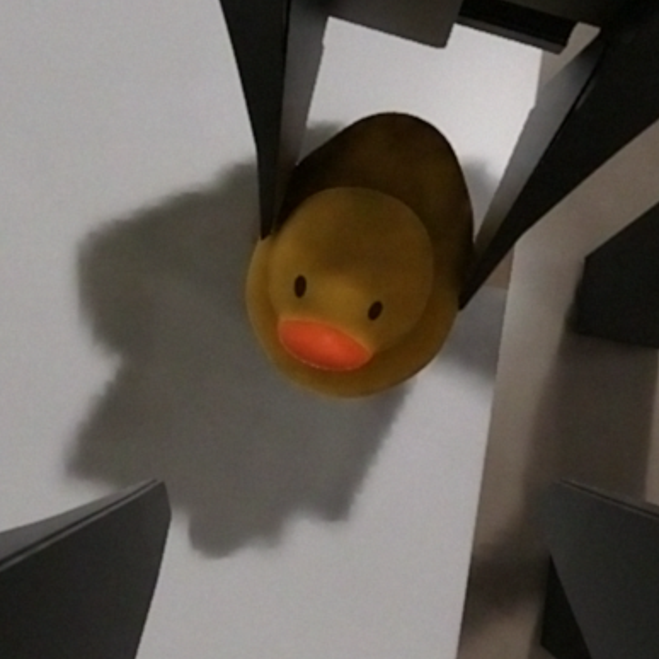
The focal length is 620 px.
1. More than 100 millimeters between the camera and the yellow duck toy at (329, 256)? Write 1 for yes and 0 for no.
1
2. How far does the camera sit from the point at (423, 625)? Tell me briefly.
266 millimeters or so.
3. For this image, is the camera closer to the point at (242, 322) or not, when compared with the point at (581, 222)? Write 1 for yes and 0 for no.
1
